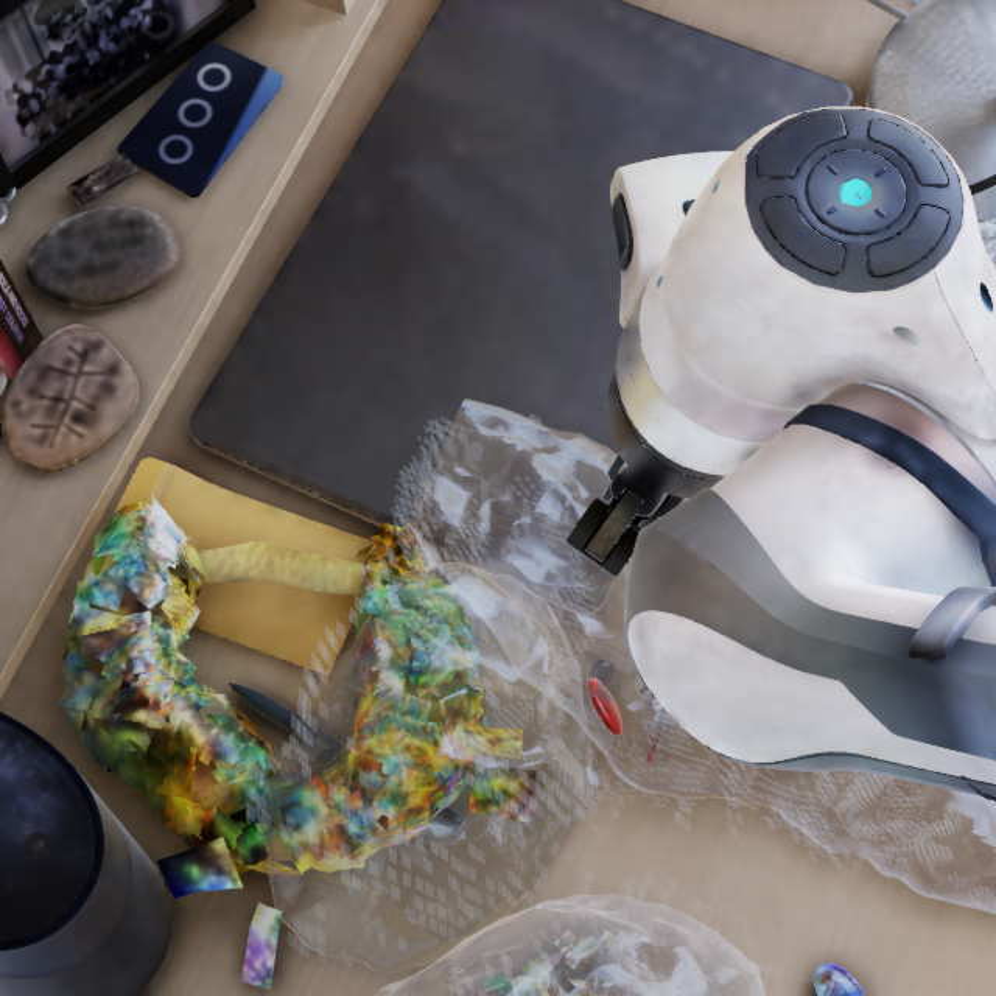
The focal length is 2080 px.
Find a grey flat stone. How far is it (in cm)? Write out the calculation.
Position in the image: (109, 268)
Edges: (29, 281), (174, 233)
Size in pixels = sqrt((174 - 29)^2 + (281 - 233)^2) = 153 px
Physical size ≈ 8.5 cm
Distance = focal length * physical size / size in pixels = 2080 * 8.5 / 153 = 115.6 cm
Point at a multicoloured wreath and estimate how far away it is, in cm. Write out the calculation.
Position in the image: (410, 715)
Edges: (156, 807), (497, 603)
Size in pixels = sqrt((497 - 156)^2 + (807 - 603)^2) = 397 px
Physical size ≈ 19.4 cm
Distance = focal length * physical size / size in pixels = 2080 * 19.4 / 397 = 101.6 cm
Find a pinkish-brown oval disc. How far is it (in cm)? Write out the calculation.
Position in the image: (77, 386)
Edges: (14, 454), (116, 351)
Size in pixels = sqrt((116 - 14)^2 + (454 - 351)^2) = 145 px
Physical size ≈ 8.0 cm
Distance = focal length * physical size / size in pixels = 2080 * 8.0 / 145 = 114.8 cm
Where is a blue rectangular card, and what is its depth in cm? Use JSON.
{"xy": [198, 142], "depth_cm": 120.3}
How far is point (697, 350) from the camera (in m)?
0.722
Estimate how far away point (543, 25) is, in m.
1.221
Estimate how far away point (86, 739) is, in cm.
104.9
